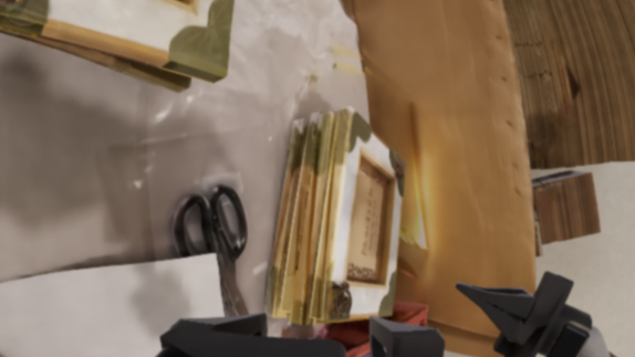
### does the scissors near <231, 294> fall within 30 cm of gripper tips
yes

### what in-plane offset gets the end effector aligned with point <505, 185> in the wrist cam view
Use a full sentence.
The sideways and vertical offset from the gripper's axis to point <505, 185> is 25.0 cm right and 6.6 cm up.

### Report the horizontal and vertical correction that brings the gripper in line with point <113, 280>. Use a full sentence.
The in-plane displacement between the gripper axis and point <113, 280> amounts to 15.3 cm left and 1.3 cm up.

